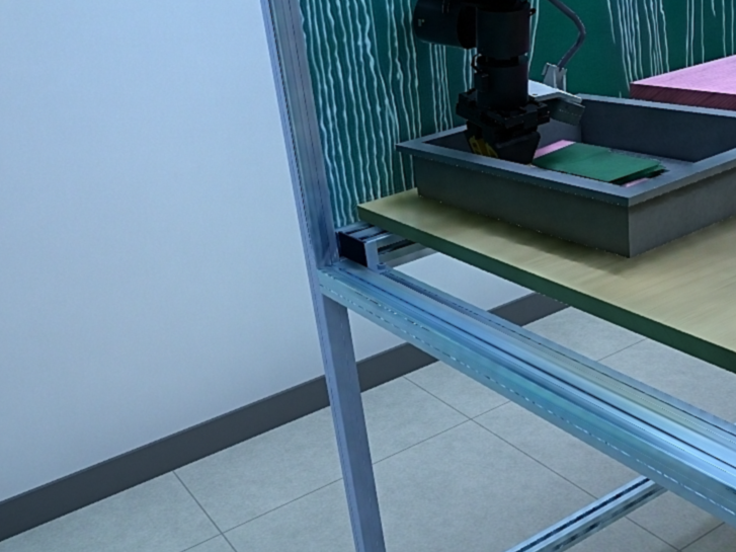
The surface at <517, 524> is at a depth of 1.7 m.
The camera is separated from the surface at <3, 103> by 1.7 m.
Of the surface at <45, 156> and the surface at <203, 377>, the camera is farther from the surface at <203, 377>.
